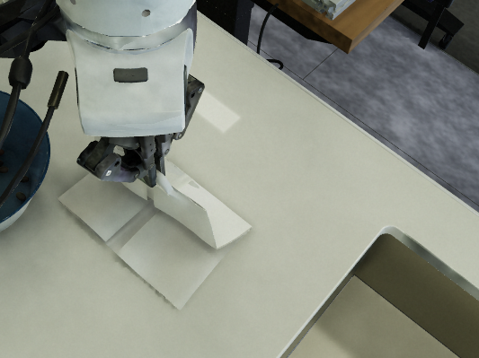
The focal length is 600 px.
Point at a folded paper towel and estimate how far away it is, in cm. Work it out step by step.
Position in the image: (171, 250)
Edges: (118, 255), (187, 175)
Size in pixels = sqrt((187 - 118)**2 + (255 - 175)**2) = 106 px
Real size ~ 11.7 cm
Depth = focal length * real size / size in pixels = 600 * 11.7 / 106 = 66.2 cm
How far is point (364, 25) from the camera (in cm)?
102.3
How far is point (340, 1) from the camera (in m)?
0.991
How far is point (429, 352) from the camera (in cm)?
77.9
